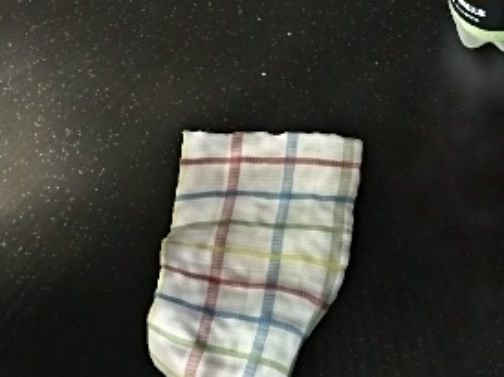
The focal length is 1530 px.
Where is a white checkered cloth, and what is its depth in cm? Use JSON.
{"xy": [270, 251], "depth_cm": 112.9}
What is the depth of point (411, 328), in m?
1.118
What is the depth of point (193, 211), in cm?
115.8
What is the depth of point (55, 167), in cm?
118.7
